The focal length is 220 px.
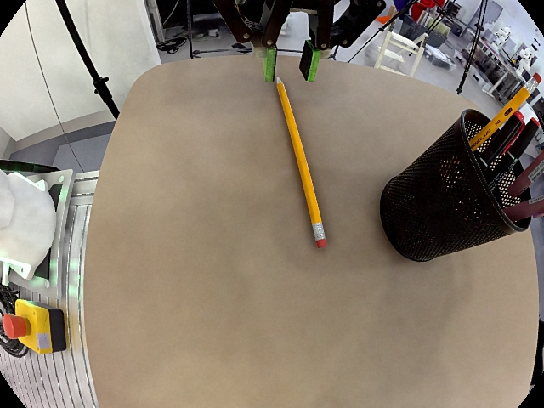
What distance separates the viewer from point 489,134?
9.1cm

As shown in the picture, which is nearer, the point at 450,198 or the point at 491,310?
the point at 450,198

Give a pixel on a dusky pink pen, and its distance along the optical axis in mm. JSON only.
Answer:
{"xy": [518, 184], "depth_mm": 74}

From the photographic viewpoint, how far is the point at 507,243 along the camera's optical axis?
16.9cm

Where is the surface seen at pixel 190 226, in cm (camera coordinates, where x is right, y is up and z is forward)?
(-5.9, -1.6, 15.3)

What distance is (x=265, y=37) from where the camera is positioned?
135mm

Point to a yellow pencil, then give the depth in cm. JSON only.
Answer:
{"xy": [480, 139], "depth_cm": 9.7}

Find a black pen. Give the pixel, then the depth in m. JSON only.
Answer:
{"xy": [507, 166], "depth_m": 0.087}

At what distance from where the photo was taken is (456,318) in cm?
13.7

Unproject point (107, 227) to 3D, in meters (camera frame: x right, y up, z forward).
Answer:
(-0.136, -0.019, 0.146)

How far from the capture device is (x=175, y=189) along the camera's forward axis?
6.38 inches

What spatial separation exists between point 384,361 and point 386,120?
0.769 ft

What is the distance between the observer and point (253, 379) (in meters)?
0.117

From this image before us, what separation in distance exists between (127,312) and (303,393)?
0.460 ft

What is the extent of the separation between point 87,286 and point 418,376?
289 millimetres

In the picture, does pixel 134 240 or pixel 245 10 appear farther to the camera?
pixel 245 10

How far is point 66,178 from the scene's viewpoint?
0.272m

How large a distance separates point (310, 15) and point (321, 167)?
133mm

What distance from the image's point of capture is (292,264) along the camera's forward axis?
0.149 meters

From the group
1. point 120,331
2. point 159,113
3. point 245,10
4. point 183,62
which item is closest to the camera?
point 120,331

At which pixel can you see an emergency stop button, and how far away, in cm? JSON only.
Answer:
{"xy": [55, 325], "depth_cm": 18.3}
